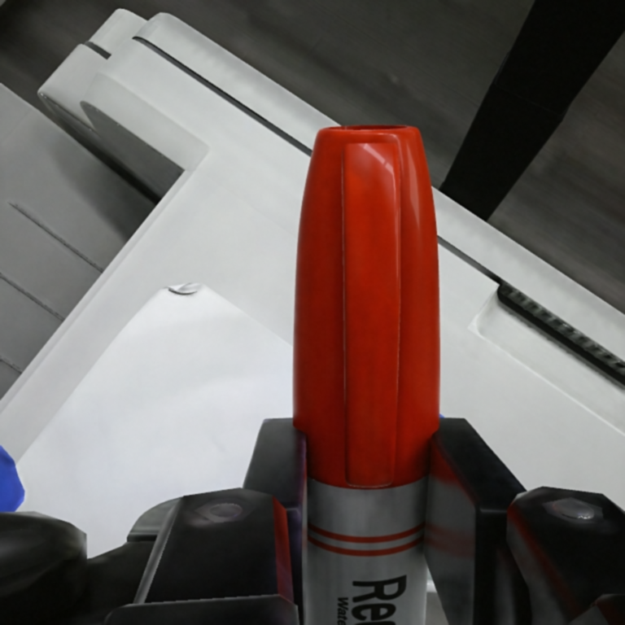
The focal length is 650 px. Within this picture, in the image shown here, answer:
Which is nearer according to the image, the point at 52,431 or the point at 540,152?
the point at 52,431

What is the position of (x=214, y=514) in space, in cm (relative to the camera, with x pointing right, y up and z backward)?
(-0.9, -1.9, -6.1)

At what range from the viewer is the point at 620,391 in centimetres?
31.0

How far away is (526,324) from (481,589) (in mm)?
260

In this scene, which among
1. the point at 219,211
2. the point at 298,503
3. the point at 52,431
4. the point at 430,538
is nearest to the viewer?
the point at 298,503

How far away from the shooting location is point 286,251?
305mm

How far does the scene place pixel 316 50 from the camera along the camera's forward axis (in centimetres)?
141.6

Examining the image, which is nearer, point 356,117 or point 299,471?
point 299,471

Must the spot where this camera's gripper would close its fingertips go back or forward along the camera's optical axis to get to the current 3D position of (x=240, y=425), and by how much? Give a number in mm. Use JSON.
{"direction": "forward", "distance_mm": 181}

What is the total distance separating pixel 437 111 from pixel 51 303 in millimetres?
1172

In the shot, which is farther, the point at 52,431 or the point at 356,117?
the point at 356,117

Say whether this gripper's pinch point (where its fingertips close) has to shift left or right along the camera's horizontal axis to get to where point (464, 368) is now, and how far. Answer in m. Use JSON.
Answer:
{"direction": "right", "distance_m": 0.060}

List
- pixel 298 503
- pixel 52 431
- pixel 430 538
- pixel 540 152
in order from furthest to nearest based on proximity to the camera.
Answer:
pixel 540 152 > pixel 52 431 > pixel 430 538 > pixel 298 503

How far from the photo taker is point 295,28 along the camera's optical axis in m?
1.426

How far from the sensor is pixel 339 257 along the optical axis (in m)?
0.085

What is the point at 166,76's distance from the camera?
32.2 centimetres

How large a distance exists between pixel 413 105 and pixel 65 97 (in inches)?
44.19

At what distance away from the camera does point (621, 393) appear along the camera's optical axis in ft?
1.015

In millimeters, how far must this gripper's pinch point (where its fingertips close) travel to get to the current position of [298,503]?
39

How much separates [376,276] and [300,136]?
0.251 meters

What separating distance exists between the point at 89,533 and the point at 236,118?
0.202 meters

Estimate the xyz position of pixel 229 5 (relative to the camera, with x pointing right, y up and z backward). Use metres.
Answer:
(-0.182, 0.678, -1.436)

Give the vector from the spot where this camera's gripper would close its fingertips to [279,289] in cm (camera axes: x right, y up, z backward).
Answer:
(-2.4, 3.8, -19.3)

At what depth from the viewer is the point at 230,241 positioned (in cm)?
30.5

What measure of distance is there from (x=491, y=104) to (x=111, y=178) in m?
0.405

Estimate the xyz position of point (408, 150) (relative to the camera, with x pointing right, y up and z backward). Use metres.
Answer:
(0.012, 0.021, -0.083)

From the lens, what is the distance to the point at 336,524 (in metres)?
0.099
